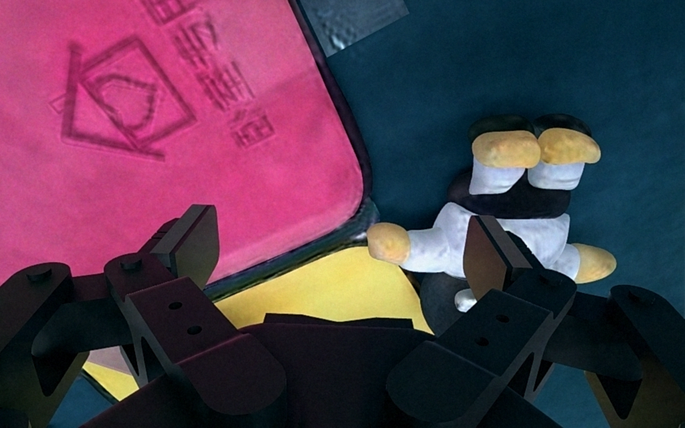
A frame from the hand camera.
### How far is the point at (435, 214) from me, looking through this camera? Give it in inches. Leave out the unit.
12.9

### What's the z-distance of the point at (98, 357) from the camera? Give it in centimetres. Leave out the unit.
29.8

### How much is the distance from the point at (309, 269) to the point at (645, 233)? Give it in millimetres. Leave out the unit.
275

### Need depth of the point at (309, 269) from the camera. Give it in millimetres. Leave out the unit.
338

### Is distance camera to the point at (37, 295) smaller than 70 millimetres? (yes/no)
no

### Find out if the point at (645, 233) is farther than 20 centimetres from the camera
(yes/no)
yes

